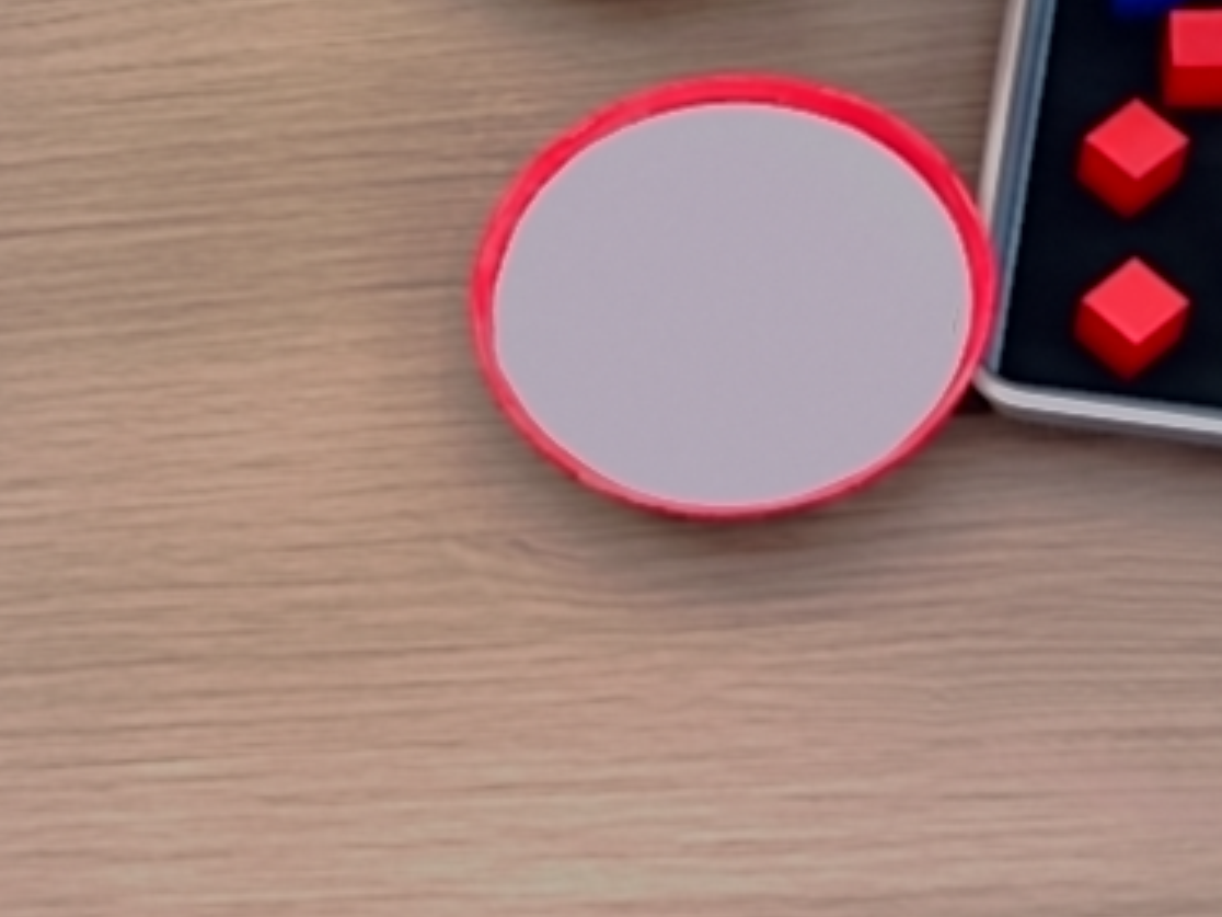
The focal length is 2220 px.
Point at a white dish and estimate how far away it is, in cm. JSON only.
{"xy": [619, 340], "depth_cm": 63.4}
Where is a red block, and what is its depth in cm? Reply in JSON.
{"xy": [1148, 146], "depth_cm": 61.7}
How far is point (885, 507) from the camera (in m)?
0.61
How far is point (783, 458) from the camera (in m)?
0.61
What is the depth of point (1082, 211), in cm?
63.3
